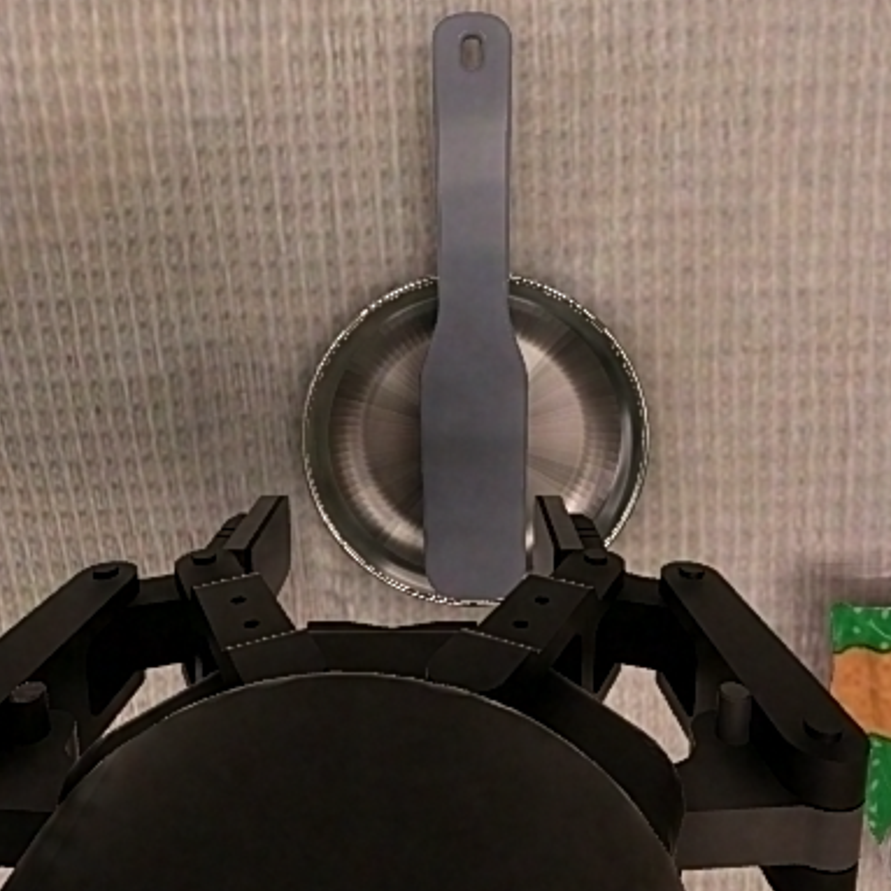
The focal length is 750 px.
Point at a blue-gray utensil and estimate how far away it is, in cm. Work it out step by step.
Location: (471, 545)
Edges: (473, 11), (473, 600)
Span in the image = 600 − 11 = 589 px
True span ≈ 20.7 cm
Depth = focal length × true span / span in the image = 750 × 20.7 / 589 = 26.4 cm
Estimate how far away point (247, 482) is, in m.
0.315
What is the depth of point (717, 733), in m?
0.114
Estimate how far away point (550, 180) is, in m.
0.294
